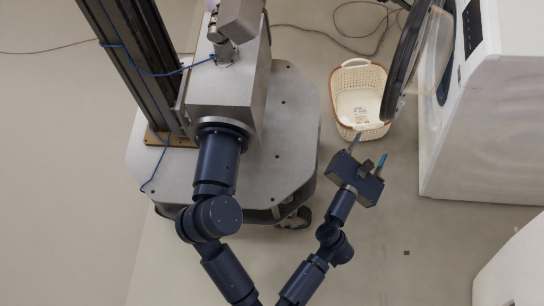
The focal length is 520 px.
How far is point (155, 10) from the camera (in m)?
1.28
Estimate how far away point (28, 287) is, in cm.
189.1
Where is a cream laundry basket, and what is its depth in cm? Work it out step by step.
Position in the image: (362, 99)
Edges: (356, 58), (363, 140)
Span in pixels = sqrt((363 - 356)^2 + (140 - 58)^2) = 82 px
Real span ≈ 31.6 cm
Distance from the camera = focal length * real span / span in pixels = 520 * 31.6 / 82 = 200.4 cm
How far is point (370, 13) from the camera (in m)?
2.31
